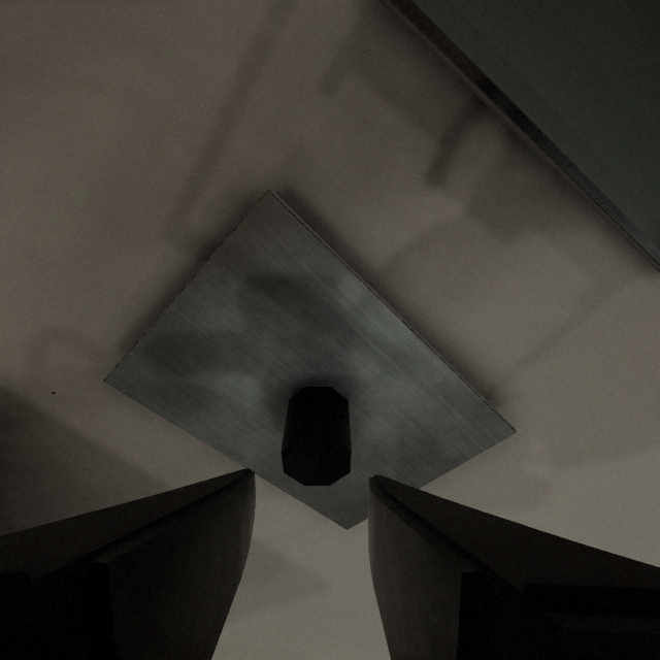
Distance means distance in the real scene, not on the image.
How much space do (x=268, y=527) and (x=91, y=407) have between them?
0.325 ft

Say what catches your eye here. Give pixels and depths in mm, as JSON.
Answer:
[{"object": "cover", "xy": [333, 411], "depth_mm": 109}]

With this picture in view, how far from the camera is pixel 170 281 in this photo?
11.4 cm

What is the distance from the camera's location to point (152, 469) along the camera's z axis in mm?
158

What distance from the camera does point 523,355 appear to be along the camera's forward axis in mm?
127

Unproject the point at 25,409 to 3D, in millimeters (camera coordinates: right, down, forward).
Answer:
(-118, 31, 141)

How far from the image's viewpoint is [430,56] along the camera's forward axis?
85 millimetres

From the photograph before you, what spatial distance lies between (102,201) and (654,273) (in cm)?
16.5

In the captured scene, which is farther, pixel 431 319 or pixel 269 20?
pixel 431 319

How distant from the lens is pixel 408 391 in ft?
0.395

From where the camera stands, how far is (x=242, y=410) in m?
0.125

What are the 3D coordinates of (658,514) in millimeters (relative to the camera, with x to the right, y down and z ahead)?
(155, 87, 172)

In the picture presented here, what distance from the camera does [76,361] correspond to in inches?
5.09

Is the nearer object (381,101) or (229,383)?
(381,101)

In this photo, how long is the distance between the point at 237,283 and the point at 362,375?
48mm

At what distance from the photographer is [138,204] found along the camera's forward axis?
10.2 centimetres

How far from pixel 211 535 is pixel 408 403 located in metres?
0.076

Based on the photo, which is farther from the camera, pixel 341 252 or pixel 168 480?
pixel 168 480
